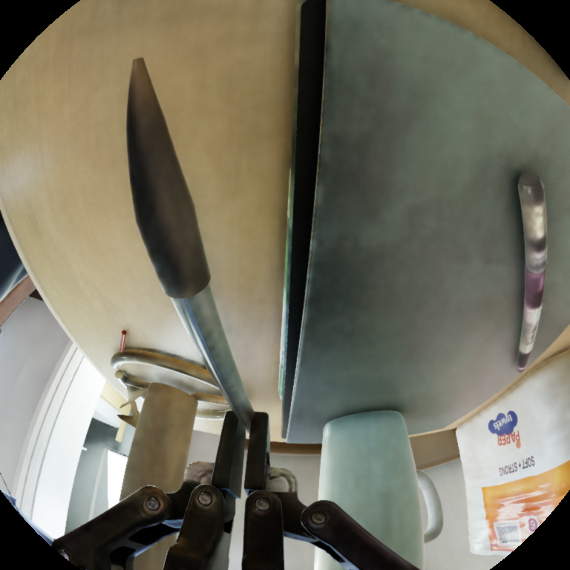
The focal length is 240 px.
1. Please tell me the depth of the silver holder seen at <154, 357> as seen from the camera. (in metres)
0.148 metres
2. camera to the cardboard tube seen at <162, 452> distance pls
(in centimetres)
13.4 centimetres
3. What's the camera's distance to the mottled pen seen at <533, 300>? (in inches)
2.6 inches
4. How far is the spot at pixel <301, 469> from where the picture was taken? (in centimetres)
86.4 centimetres
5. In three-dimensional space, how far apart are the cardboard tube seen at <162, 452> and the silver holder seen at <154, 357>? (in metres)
0.075 metres
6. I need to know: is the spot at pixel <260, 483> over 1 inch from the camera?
Yes
